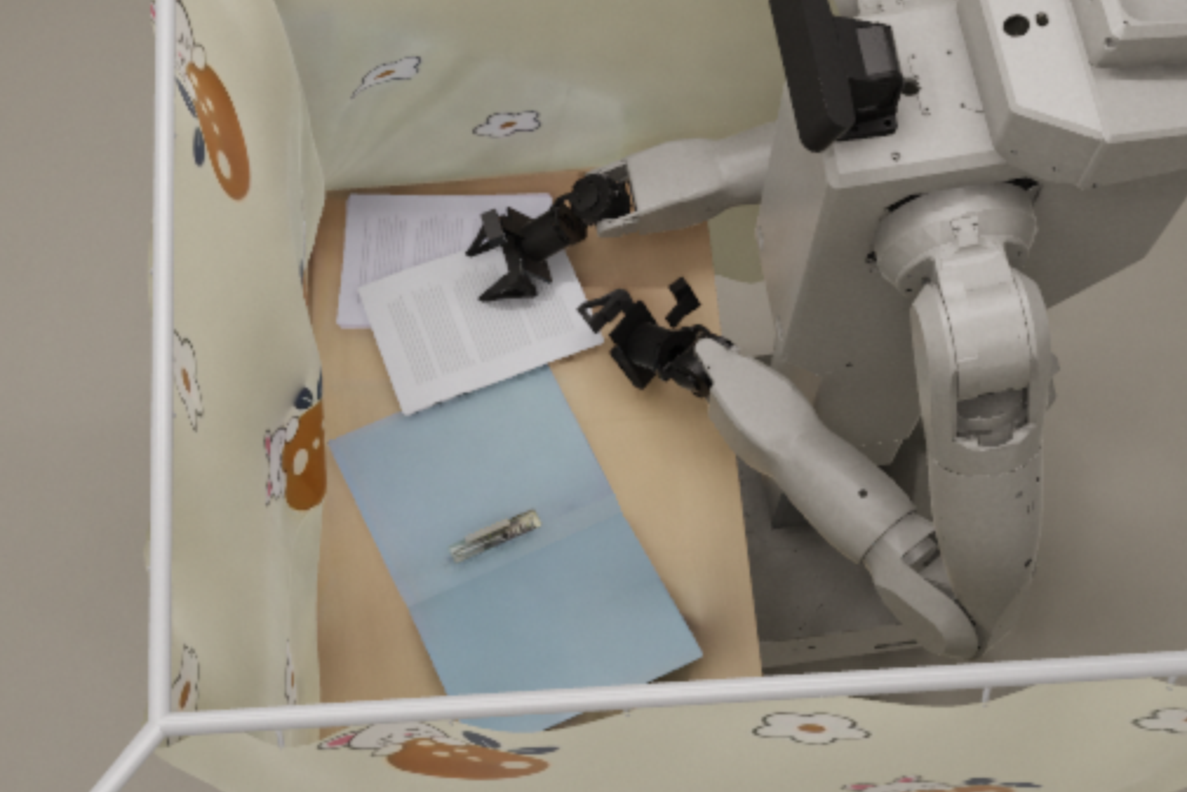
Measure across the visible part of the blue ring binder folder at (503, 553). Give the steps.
Real size ≈ 31.9 cm
Opposite edges: (404, 601), (616, 500)
Apparent size = √((616 - 404)² + (601 - 500)²) = 235 px
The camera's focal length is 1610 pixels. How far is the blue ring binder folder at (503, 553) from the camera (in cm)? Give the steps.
Distance = focal length · real size / apparent size = 1610 · 31.9 / 235 = 218.5 cm
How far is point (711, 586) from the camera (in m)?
2.14
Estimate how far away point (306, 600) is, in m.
1.93
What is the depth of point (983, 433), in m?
1.62
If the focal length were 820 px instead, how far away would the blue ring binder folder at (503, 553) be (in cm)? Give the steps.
Distance = focal length · real size / apparent size = 820 · 31.9 / 235 = 111.3 cm
